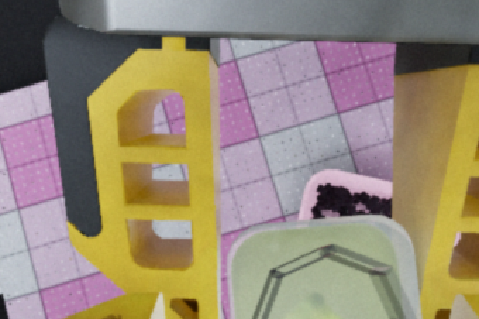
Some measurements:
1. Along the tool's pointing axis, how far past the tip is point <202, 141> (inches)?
Looks like 1 in.
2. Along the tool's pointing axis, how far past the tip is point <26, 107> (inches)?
Looks like 5 in.
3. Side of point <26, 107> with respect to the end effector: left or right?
Left, as far as I can tell.
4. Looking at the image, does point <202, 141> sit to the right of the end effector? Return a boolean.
False
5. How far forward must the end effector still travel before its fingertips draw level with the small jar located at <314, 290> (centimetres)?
Estimated 1 cm.
